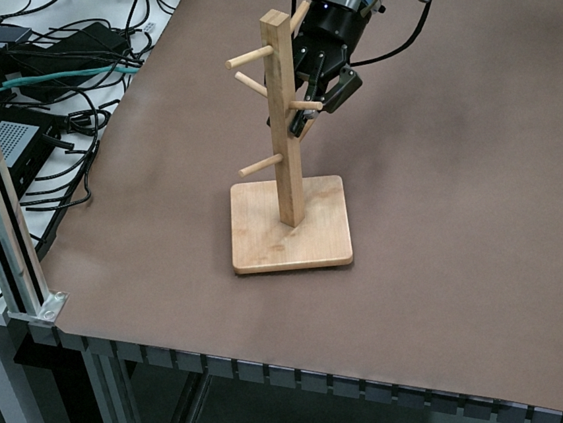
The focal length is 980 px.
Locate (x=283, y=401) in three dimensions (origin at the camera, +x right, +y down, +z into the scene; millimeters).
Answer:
(4, 395, 2033)

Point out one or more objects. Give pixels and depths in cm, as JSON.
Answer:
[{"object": "wooden cup rack", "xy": [299, 221], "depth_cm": 132.0}]

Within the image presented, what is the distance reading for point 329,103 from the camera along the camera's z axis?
1181mm

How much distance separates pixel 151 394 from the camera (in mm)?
2061

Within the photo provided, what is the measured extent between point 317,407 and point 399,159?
0.760 meters

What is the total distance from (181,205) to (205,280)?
14.8 cm

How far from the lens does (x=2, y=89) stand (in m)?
1.502

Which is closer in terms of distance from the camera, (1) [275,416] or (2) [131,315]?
(2) [131,315]

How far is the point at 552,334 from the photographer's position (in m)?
1.201

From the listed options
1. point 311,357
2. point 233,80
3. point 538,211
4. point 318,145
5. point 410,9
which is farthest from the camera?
point 410,9

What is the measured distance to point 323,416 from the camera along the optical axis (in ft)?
6.568

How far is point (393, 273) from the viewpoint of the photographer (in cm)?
128.3

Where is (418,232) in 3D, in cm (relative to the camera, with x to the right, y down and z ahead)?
(18.7, 2.8, 133.3)

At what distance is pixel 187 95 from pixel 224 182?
8.49 inches

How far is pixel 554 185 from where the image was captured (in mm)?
1385

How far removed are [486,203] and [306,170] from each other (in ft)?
0.866

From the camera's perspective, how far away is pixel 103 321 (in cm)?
125.0
